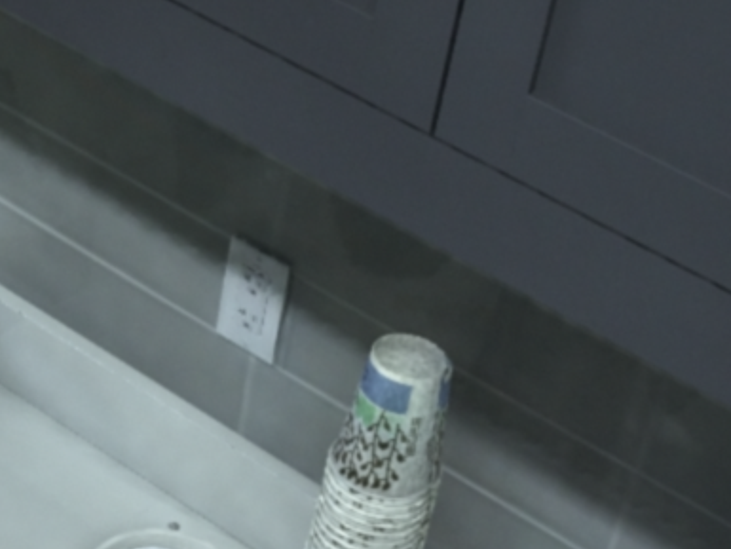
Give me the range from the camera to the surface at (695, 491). 6ft
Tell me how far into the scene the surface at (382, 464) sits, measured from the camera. 6ft
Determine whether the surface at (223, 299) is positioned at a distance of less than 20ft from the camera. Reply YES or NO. YES
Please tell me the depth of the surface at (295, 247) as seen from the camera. 7ft
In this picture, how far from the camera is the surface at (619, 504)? 6ft
